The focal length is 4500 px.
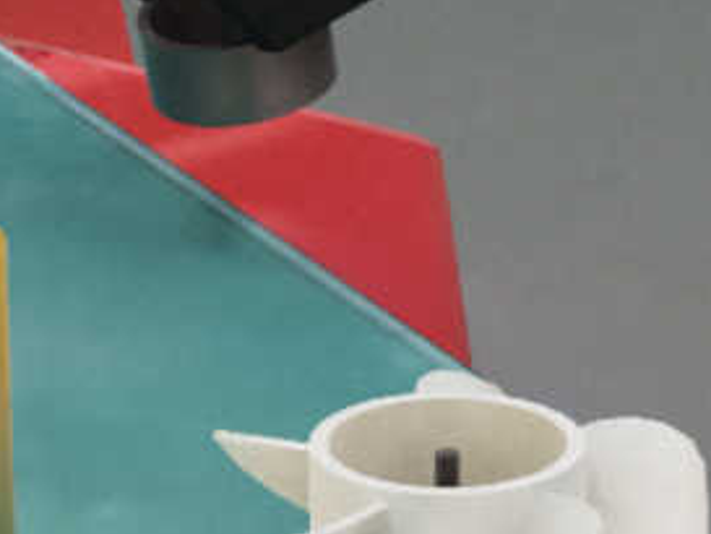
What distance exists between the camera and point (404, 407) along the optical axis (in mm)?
410

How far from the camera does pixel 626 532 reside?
402 mm

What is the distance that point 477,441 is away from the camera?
411 millimetres

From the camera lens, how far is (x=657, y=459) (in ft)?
1.330

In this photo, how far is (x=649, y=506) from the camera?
40.3 cm

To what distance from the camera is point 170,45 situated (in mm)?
492

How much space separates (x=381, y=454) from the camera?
41.0 cm

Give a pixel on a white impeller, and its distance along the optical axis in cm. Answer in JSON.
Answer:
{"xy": [558, 527], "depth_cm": 38.9}
